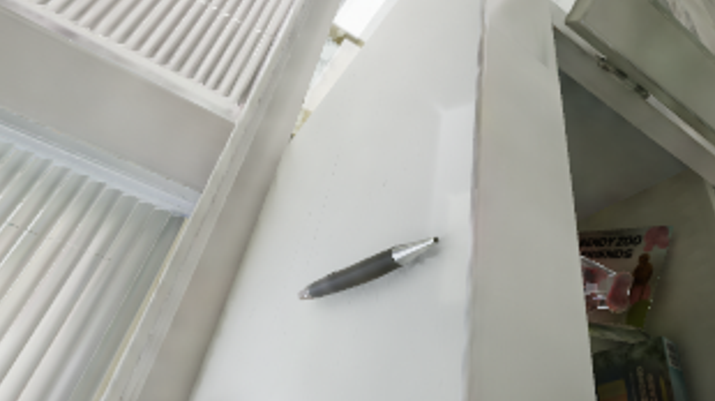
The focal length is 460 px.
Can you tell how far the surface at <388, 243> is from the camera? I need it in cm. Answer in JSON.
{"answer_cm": 23.0}

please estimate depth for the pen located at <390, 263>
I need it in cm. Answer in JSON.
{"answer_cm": 19.9}

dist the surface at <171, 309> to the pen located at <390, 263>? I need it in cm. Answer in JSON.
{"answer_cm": 39.0}

